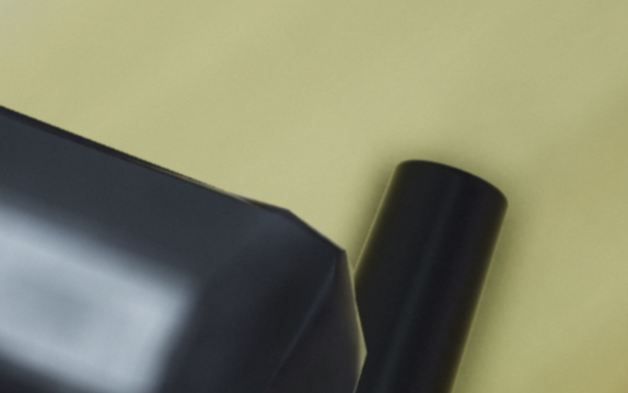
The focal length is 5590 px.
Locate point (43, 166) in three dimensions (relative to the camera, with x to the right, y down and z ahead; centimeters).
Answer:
(-2.0, -0.2, 40.9)

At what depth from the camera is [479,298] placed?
0.60 meters

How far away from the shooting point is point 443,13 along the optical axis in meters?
0.62

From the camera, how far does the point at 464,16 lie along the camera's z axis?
0.62 metres

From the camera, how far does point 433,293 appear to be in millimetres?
596

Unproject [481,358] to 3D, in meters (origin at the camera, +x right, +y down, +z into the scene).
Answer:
(0.018, 0.018, 0.609)

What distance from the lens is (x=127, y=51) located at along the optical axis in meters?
0.62

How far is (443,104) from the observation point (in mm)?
618

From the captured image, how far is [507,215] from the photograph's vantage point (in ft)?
2.01

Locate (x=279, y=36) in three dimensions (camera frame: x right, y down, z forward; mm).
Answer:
(-4, -18, 621)

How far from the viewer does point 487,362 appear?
60.9cm

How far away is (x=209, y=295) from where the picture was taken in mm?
406
